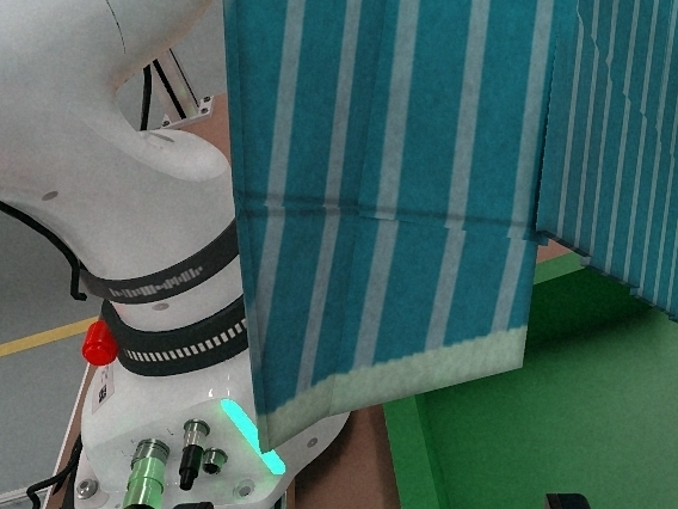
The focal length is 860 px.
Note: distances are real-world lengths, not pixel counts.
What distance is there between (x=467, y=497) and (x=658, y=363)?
0.17 m

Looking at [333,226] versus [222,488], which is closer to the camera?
[333,226]

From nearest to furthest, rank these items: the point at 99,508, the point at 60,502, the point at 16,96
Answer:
1. the point at 16,96
2. the point at 99,508
3. the point at 60,502

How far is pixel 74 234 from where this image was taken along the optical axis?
0.51 metres

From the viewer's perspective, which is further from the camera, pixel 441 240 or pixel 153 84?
pixel 153 84

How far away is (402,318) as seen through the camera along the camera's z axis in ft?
0.89

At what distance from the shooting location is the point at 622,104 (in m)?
0.36

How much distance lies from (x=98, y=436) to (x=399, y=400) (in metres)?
0.21

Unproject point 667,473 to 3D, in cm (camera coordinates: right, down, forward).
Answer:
(20.3, 13.5, 52.4)

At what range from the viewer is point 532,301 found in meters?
0.62

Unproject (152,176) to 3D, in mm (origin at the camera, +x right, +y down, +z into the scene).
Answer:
(-104, -44, 487)

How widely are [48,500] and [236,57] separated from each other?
0.60 metres

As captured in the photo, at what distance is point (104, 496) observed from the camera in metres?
0.64

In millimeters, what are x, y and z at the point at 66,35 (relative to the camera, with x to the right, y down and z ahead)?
(-135, -109, 433)

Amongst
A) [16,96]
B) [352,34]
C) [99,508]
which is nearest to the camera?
[352,34]

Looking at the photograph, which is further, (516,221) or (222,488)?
(222,488)

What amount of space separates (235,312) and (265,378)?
0.32 meters

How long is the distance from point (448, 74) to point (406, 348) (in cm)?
8.7

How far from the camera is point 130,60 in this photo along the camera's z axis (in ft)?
1.58

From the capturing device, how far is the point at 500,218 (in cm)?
27.9

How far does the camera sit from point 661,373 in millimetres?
585

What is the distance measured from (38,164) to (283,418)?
25.6 centimetres

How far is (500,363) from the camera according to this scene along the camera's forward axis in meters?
0.30
